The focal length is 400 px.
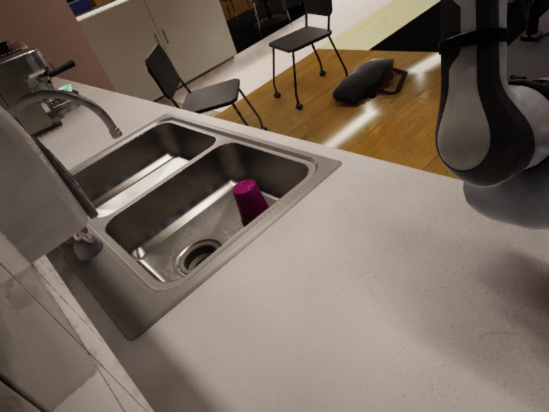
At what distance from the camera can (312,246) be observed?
0.72m

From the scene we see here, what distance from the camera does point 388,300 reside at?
0.59 m

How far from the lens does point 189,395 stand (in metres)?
0.56

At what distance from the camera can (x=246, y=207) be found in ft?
3.11

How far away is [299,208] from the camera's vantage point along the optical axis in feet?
2.67

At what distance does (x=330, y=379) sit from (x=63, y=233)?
40.9 centimetres

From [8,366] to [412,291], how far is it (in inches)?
20.68

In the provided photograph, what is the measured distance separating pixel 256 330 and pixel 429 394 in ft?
0.83

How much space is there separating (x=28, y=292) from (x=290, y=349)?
0.35 metres

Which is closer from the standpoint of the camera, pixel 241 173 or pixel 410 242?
pixel 410 242

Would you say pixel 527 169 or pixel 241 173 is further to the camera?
pixel 241 173

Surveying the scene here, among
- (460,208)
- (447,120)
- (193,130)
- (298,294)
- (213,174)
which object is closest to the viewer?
(447,120)

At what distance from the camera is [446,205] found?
0.70 meters

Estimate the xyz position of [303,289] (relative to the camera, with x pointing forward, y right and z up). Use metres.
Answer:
(0.646, 0.046, -0.134)

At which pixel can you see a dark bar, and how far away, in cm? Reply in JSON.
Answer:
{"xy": [70, 185], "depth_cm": 56.7}

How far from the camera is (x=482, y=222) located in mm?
649

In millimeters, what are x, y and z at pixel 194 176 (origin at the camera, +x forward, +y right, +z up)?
(1124, -225, 83)

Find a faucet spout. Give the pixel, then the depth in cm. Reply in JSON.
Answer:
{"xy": [98, 111], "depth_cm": 82.6}

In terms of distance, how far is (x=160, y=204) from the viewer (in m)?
1.08
